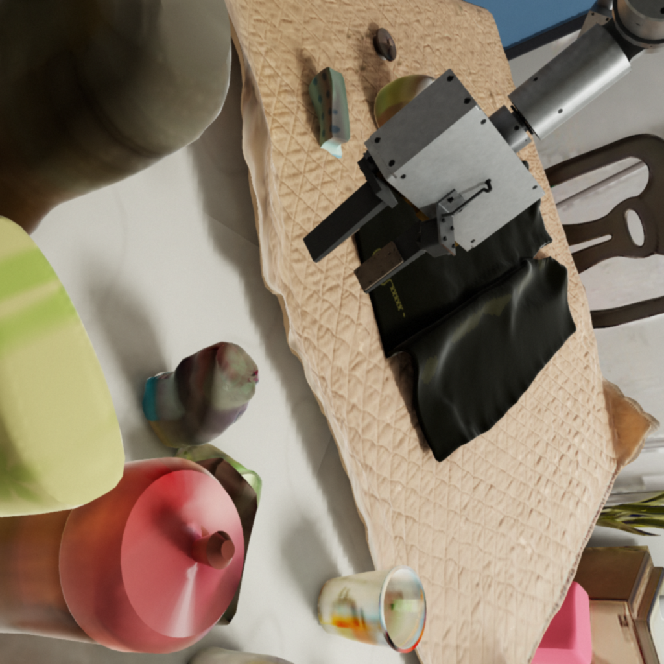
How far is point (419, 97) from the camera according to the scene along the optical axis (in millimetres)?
549

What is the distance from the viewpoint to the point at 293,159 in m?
0.788

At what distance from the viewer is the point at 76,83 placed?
14.75 inches

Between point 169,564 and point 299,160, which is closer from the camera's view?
point 169,564

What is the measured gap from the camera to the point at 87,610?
31.6 cm

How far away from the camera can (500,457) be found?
41.18 inches

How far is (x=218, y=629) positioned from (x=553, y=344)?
2.817ft

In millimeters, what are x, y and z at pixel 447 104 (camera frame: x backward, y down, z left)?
(-533, -163, -83)

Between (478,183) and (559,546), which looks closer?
(478,183)

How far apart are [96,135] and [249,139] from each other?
29.2cm

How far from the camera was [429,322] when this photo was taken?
941 mm

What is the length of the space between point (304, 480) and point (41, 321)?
468 mm

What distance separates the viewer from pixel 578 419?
1.313 meters

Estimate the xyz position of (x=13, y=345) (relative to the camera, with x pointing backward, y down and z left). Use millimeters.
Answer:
(-267, 5, 114)

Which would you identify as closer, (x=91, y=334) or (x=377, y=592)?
(x=91, y=334)

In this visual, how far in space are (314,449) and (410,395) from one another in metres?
0.192

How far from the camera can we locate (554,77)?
0.551 metres
